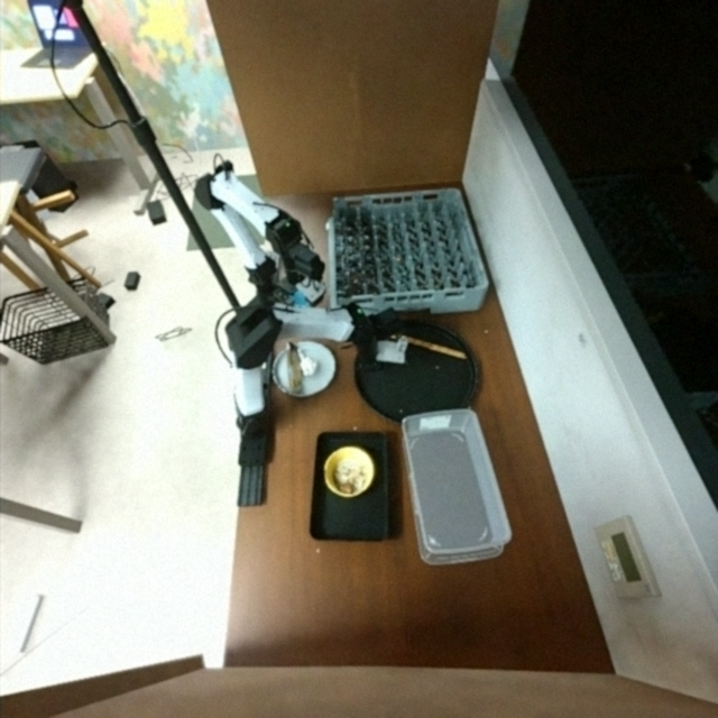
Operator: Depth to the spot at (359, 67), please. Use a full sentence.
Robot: The photo places the spot at (359, 67) at a depth of 130 centimetres.
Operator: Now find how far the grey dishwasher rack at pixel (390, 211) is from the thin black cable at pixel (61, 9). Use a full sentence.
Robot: The distance separating the thin black cable at pixel (61, 9) and the grey dishwasher rack at pixel (390, 211) is roughly 119 centimetres.
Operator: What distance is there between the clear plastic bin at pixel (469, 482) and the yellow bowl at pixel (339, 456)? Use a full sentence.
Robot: Taking depth into account, the clear plastic bin at pixel (469, 482) and the yellow bowl at pixel (339, 456) are 34 centimetres apart.
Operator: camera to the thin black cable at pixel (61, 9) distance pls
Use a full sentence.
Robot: The camera depth at the thin black cable at pixel (61, 9) is 45 centimetres.
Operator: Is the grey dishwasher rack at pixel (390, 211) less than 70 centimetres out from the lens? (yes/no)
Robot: No.
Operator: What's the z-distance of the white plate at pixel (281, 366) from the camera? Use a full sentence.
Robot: Relative to the camera, the white plate at pixel (281, 366) sits at a depth of 123 centimetres.
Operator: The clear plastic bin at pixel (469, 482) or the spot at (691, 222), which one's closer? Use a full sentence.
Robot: Of the spot at (691, 222) and the clear plastic bin at pixel (469, 482), the shallower in depth is the spot at (691, 222).
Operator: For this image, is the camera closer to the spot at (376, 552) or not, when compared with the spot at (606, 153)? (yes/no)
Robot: No.
